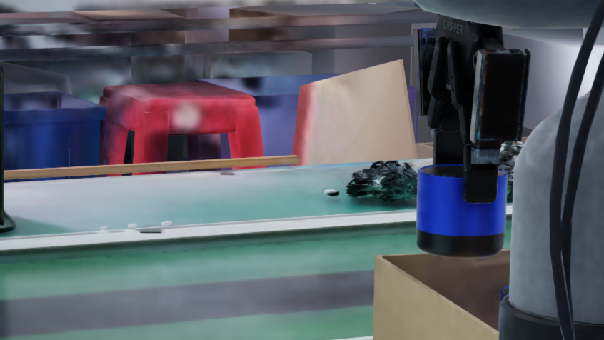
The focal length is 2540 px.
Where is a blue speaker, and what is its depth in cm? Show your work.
Position in the image: (457, 217)
Endpoints: (416, 209), (506, 213)
Size in pixels = √((506 - 416)² + (213 - 209)²) = 90 px
Physical size ≈ 5.9 cm
Distance = focal length · physical size / size in pixels = 2540 · 5.9 / 90 = 166.5 cm
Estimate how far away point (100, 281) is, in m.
2.084
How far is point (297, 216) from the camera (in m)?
2.355
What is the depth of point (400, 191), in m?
2.433
